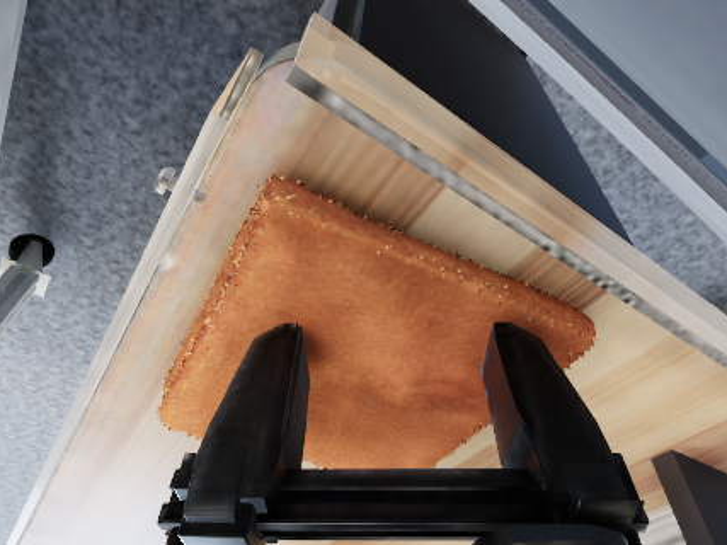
How far into the scene is pixel [188, 46], counting from the camera?
(a) 94 cm
(b) 60 cm

b

What depth would a depth sensor at the camera report for pixel [503, 498]?
(a) 5 cm
(b) 10 cm
(c) 4 cm
(d) 7 cm

b

Now determine: pixel [484, 513] or pixel [332, 300], which is farther from the camera?
(a) pixel [332, 300]
(b) pixel [484, 513]

a

What depth would a depth sensor at the camera report for pixel [82, 198]?
(a) 75 cm
(b) 47 cm

a

From where this photo was taken, how far away is pixel [273, 244]?
(a) 1 cm
(b) 11 cm
(c) 5 cm
(d) 3 cm

b

